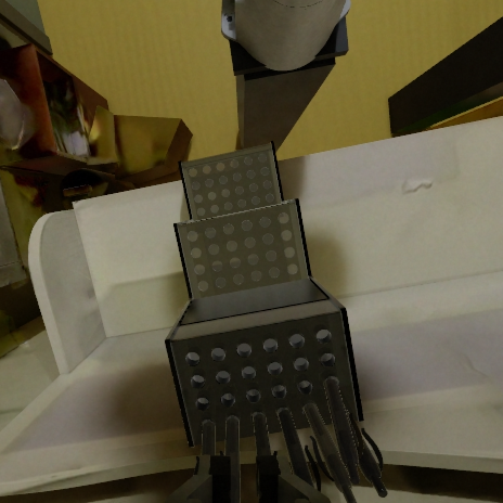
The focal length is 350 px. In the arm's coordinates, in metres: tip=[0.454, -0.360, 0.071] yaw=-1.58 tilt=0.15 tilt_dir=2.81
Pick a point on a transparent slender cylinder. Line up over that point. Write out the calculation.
Transparent slender cylinder: at (207, 430)
Going straight down, the gripper lands at: (242, 369)
Gap right in the image ≈ -0.027 m
Gap up in the image ≈ -0.045 m
Image right, in the arm's axes = (cos(yaw), sin(yaw)) = (cos(-1.58), sin(-1.58)) = (-0.009, -1.000)
Image up, in the arm's axes = (-sin(yaw), cos(yaw)) = (1.000, -0.009)
Move = gap right × image right + gap up × image up = -0.027 × (-0.009, -1.000) + (-0.045) × (1.000, -0.009) = (-0.045, 0.027) m
Target = tip + move = (0.454, -0.360) + (-0.045, 0.027) = (0.409, -0.333) m
Length of the move = √((-0.045)² + 0.027²) = 0.052 m
Lined up to begin with (within 0.02 m)? 0.052 ≥ 0.02, so no
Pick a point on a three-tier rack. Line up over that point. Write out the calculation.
Three-tier rack: at (281, 319)
Going straight down, the gripper lands at: (242, 369)
Gap right in the image ≈ 0.031 m
Gap up in the image ≈ 0.037 m
Image right, in the arm's axes = (cos(yaw), sin(yaw)) = (cos(-1.58), sin(-1.58)) = (-0.009, -1.000)
Image up, in the arm's axes = (-sin(yaw), cos(yaw)) = (1.000, -0.009)
Move = gap right × image right + gap up × image up = 0.031 × (-0.009, -1.000) + 0.037 × (1.000, -0.009) = (0.037, -0.031) m
Target = tip + move = (0.454, -0.360) + (0.037, -0.031) = (0.491, -0.391) m
Length of the move = √(0.037² + (-0.031)²) = 0.048 m
Lined up to begin with (within 0.02 m)? 0.048 ≥ 0.02, so no
